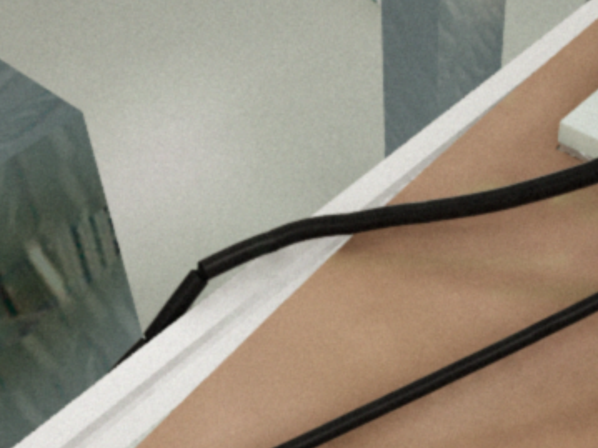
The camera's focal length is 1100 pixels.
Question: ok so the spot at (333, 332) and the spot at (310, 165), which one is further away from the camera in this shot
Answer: the spot at (310, 165)

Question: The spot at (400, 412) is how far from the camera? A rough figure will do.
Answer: 43 cm

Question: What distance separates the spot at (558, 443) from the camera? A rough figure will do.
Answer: 41 cm

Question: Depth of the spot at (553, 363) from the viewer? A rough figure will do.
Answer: 44 cm

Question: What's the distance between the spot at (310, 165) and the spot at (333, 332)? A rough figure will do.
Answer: 122 cm

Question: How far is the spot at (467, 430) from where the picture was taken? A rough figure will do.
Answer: 42 cm

